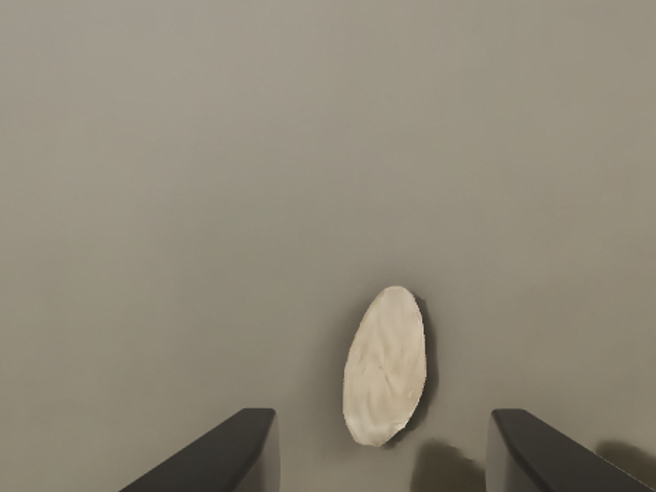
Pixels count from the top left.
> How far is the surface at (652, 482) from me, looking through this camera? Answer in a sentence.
From the lens, the surface at (652, 482) is about 144 millimetres away.
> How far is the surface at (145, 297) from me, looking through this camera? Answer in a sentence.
From the lens, the surface at (145, 297) is about 150 millimetres away.
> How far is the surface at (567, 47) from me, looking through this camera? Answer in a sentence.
From the lens, the surface at (567, 47) is about 139 millimetres away.
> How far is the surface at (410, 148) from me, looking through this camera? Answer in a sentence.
From the lens, the surface at (410, 148) is about 143 millimetres away.
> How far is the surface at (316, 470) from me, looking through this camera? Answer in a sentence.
From the lens, the surface at (316, 470) is about 150 millimetres away.
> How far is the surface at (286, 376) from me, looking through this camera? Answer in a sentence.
From the lens, the surface at (286, 376) is about 149 millimetres away.
